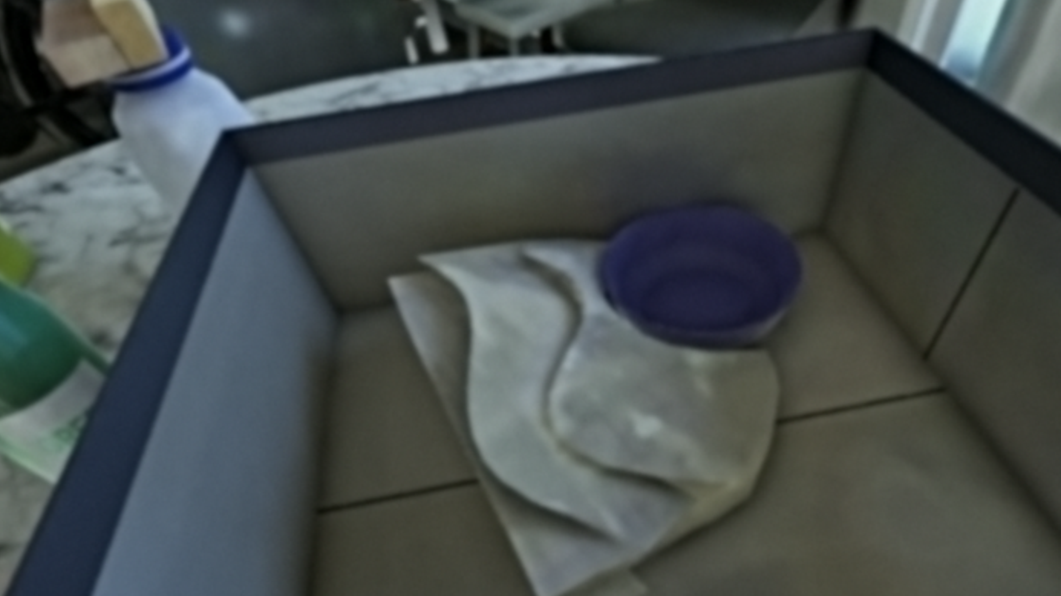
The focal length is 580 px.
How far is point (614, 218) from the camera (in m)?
0.314
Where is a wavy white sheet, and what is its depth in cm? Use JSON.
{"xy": [499, 351], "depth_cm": 22.3}
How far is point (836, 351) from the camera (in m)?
0.285
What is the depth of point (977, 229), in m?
0.228
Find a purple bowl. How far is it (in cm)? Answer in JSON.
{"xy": [660, 287], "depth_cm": 32.0}
